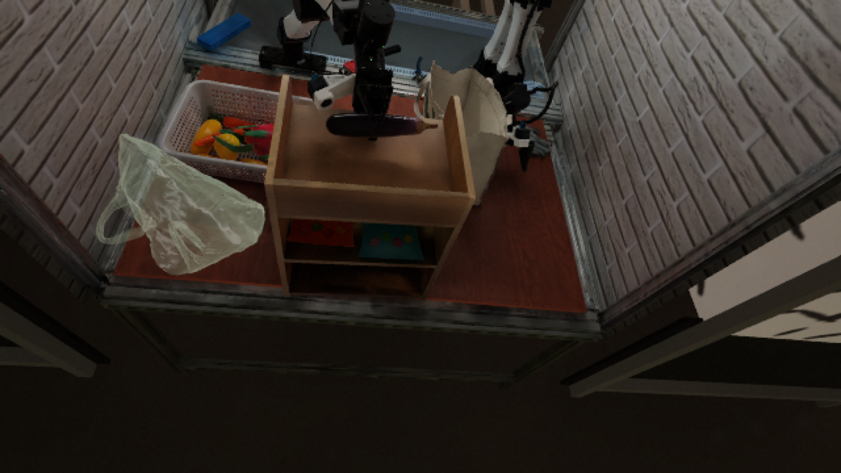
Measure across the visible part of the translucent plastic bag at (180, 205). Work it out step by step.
True span: about 22.3 cm
Edge pixels: (155, 259), (197, 170)
Span in the image = sqrt((197 - 155)^2 + (259 - 170)^2) = 98 px
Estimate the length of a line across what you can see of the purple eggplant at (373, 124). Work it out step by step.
True span: about 20.1 cm
Edge pixels: (325, 124), (437, 124)
Span in the image = 437 - 325 = 112 px
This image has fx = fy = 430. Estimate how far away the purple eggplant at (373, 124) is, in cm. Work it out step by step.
Distance from the camera = focal length * true span / span in the image = 430 * 20.1 / 112 = 77.2 cm
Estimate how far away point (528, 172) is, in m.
1.315
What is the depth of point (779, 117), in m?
0.719
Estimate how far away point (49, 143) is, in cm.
75.5
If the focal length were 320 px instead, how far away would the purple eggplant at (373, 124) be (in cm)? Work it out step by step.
Distance from the camera = focal length * true span / span in the image = 320 * 20.1 / 112 = 57.4 cm
